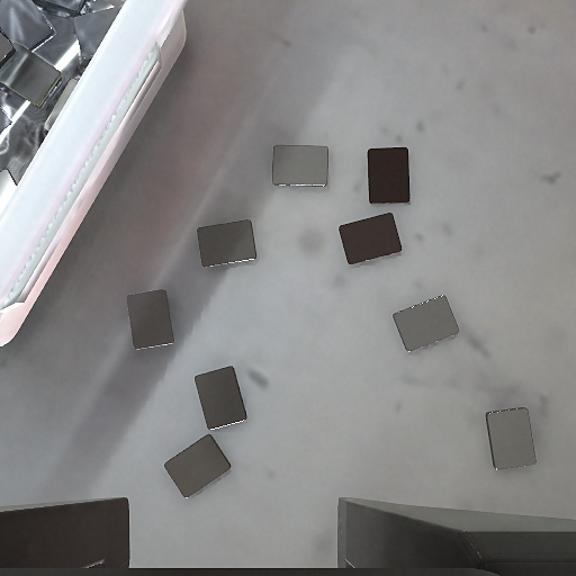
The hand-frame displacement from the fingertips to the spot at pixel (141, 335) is 0.04 m left, 0.03 m up and 0.08 m forward.
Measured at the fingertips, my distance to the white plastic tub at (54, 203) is 0.08 m.
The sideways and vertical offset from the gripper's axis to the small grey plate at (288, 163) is 0.01 m right and 0.08 m up.
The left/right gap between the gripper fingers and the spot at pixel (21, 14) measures 0.08 m left.
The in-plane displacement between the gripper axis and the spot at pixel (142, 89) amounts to 0.02 m left and 0.09 m up.
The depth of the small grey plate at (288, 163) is 0.20 m.
